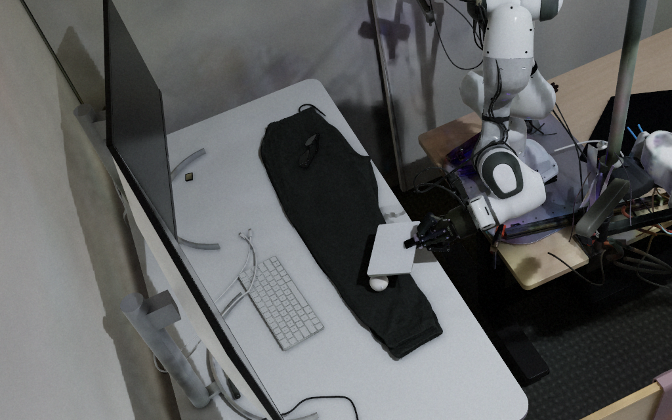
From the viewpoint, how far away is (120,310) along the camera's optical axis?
1.62m

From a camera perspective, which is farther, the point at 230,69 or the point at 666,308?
the point at 666,308

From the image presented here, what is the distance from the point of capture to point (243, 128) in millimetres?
2280

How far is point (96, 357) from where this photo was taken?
4.187 ft

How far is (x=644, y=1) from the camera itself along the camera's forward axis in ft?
4.45

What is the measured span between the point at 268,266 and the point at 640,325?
4.980 feet

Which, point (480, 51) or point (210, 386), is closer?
point (210, 386)

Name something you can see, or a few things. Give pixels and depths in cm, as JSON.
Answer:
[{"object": "large black monitor", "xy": [155, 317], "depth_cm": 138.5}, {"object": "white keyboard", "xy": [285, 319], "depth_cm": 177.0}, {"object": "white rectangular slab", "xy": [383, 252], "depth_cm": 175.2}, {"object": "black trousers", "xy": [326, 197], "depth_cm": 199.9}, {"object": "eyeglasses", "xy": [305, 157], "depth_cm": 209.4}]

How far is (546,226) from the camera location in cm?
201.8

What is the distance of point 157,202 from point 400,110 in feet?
4.63

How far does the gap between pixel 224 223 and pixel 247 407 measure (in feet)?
1.91

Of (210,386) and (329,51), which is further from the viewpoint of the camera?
(329,51)

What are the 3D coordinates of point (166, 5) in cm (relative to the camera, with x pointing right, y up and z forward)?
(-53.5, 64.5, 222.2)

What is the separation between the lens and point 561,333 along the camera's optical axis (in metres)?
2.64

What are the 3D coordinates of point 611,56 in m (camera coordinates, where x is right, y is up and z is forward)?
(0.964, 0.539, 2.468)

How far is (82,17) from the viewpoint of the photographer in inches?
84.44

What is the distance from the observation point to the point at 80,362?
1171 mm

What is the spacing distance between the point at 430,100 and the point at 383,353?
4.810 ft
